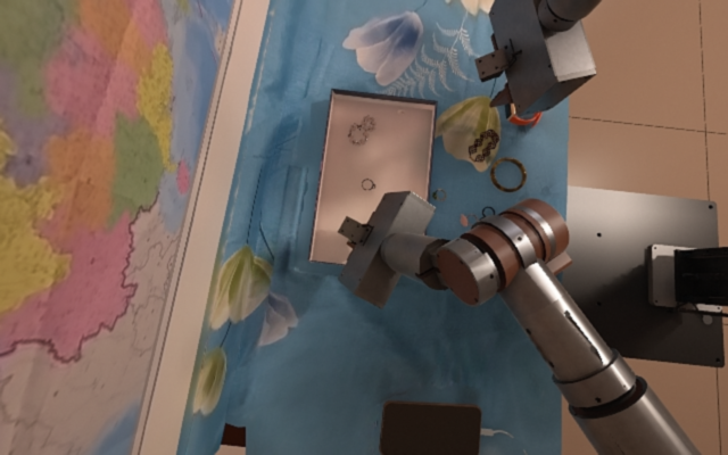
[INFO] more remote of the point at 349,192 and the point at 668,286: The point at 668,286.
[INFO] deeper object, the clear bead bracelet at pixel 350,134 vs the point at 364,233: The clear bead bracelet at pixel 350,134.
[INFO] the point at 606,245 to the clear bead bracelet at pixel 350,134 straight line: 33 inches.
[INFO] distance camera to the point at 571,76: 13 inches.
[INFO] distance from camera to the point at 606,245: 37 inches.
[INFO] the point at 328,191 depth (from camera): 23 inches.
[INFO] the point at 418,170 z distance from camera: 23 inches.
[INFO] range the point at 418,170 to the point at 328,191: 6 inches.
